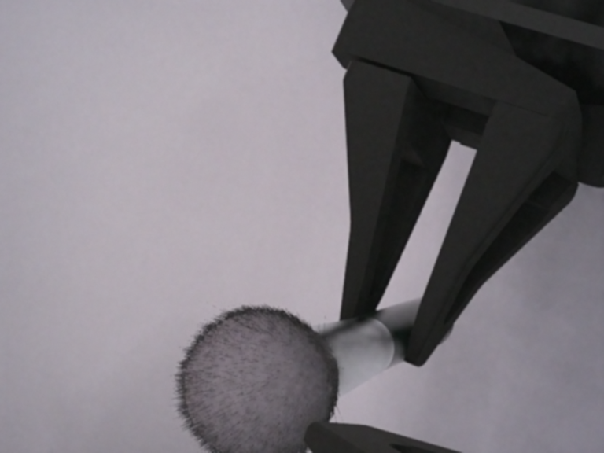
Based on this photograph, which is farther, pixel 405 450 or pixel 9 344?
pixel 9 344

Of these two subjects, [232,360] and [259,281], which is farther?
[259,281]

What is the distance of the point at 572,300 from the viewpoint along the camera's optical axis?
1.716 feet

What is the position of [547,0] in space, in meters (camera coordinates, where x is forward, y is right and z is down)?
(0.314, 0.068, -0.063)

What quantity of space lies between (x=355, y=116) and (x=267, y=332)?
0.333ft

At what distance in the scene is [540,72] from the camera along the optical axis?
30.7 centimetres

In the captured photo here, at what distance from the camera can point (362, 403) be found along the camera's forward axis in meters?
0.512

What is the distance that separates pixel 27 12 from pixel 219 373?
0.362 metres

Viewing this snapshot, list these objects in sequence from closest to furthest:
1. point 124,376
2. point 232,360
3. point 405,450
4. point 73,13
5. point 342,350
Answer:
point 405,450, point 232,360, point 342,350, point 124,376, point 73,13

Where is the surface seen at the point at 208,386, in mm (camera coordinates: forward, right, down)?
(231, -19, 33)

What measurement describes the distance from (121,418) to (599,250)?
23.3cm

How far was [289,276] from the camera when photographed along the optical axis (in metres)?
0.523

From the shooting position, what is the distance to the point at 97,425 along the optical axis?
507mm

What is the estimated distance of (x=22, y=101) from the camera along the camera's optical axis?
537 millimetres

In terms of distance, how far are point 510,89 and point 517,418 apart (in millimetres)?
243

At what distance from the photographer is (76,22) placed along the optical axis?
545 millimetres

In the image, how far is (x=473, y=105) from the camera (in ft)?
1.055
